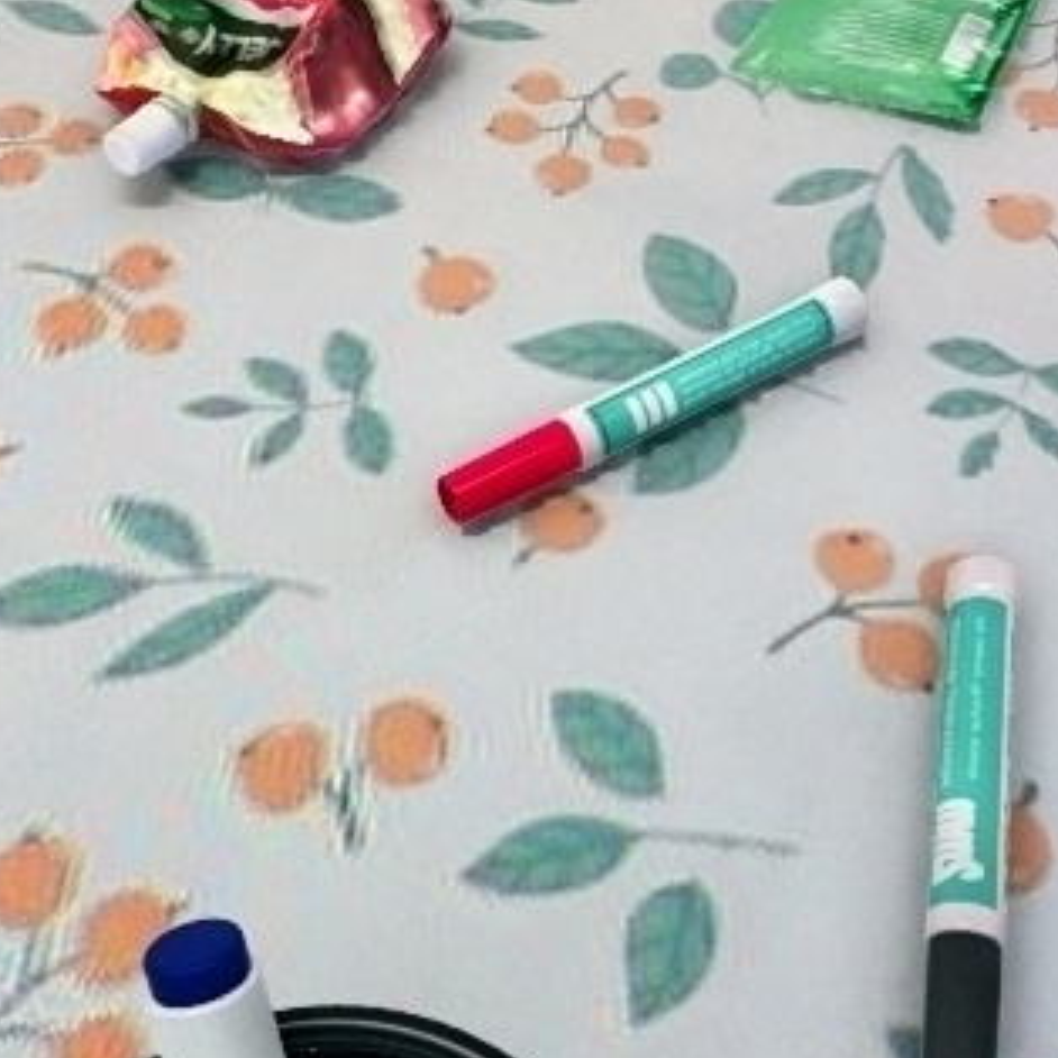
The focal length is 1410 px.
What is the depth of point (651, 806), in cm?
32.5
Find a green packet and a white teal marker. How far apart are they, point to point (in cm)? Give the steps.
Green packet: pixel (847, 32), depth ~ 50.1 cm
White teal marker: pixel (978, 581), depth ~ 34.3 cm
Difference across the image ~ 19.9 cm
Depth difference = 50.1 - 34.3 = 15.8 cm
Distance = sqrt(difference across the image**2 + depth difference**2) = sqrt(19.9**2 + 15.8**2) = 25.4 cm
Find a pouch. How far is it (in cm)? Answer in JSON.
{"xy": [331, 62], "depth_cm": 45.4}
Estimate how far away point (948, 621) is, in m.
0.34
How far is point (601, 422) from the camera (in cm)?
37.6
